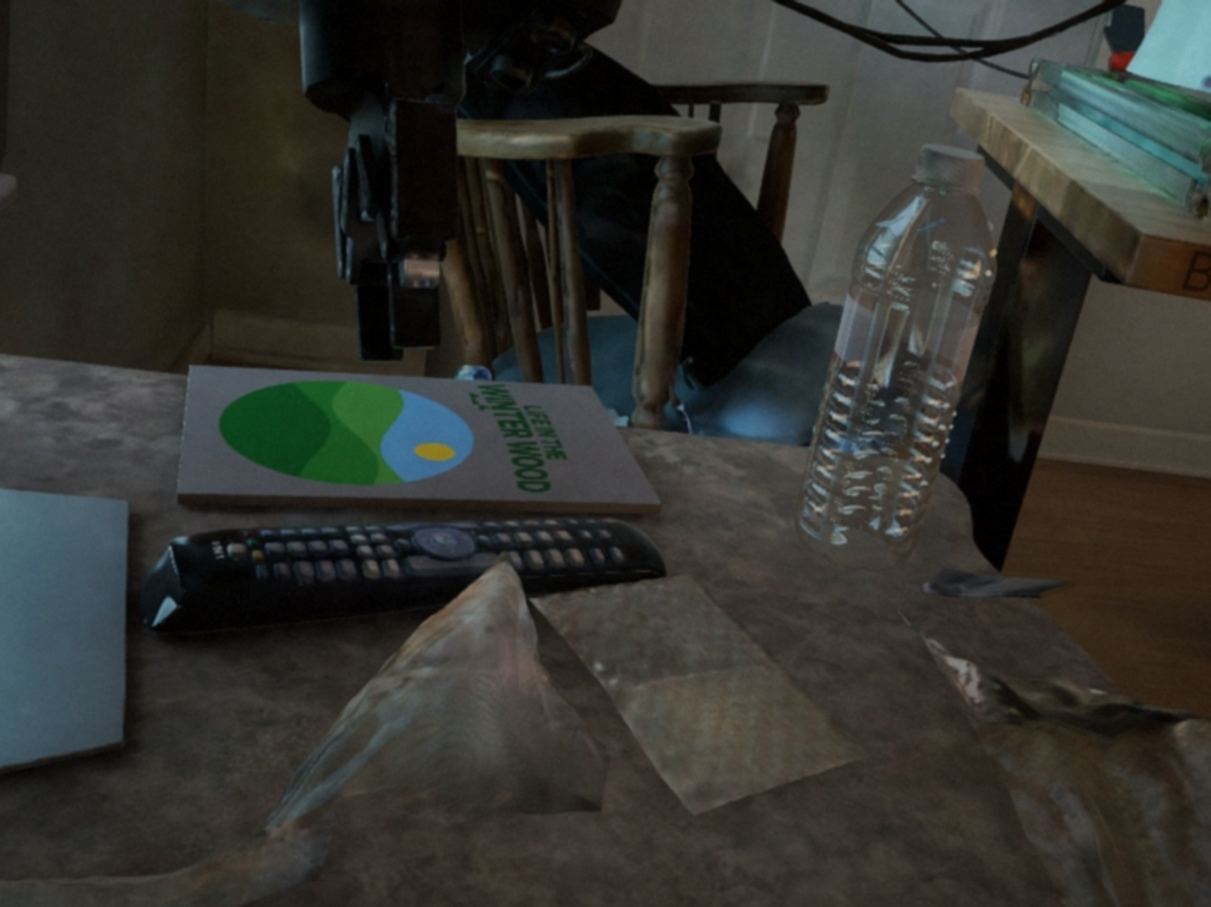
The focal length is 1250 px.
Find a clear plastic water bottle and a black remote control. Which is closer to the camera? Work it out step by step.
Clear plastic water bottle: pixel (921, 280), depth ≈ 54.5 cm
Black remote control: pixel (197, 588), depth ≈ 46.3 cm
Compare the depths: 46.3 < 54.5
Answer: black remote control
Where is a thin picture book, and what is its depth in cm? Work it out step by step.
Position in the image: (440, 434)
Endpoints: (183, 435), (625, 443)
Size in the image = √((625 − 183)² + (443 − 435)²) = 442 px
Real size ≈ 22.6 cm
Distance from the camera = focal length × real size / size in the image = 1250 × 22.6 / 442 = 63.9 cm
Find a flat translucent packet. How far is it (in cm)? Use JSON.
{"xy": [642, 644], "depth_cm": 49.9}
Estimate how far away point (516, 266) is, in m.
1.030
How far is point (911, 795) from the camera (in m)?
0.462
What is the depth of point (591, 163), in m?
1.042
